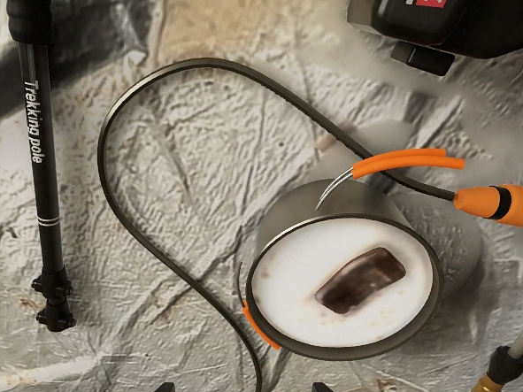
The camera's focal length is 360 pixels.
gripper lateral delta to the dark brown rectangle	8.0 centimetres right
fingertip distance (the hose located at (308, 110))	17.3 centimetres
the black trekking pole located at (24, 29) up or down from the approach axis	up
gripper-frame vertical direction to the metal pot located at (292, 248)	up
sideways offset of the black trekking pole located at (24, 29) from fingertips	12.8 centimetres left
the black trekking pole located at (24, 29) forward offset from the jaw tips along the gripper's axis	12.6 centimetres
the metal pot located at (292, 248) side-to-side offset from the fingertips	3.2 centimetres right
